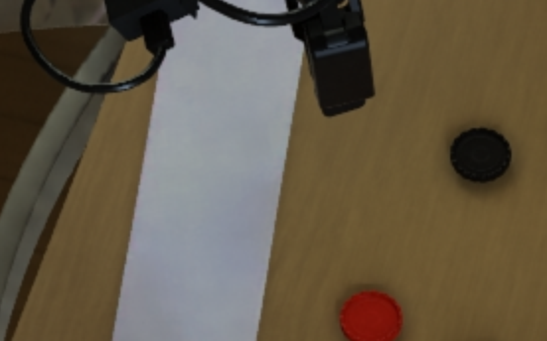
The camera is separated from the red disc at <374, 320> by 2.2m.
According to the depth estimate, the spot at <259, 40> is 2.3m from the camera.
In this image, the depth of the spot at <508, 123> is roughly 2.3m.
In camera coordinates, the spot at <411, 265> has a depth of 2.2m.
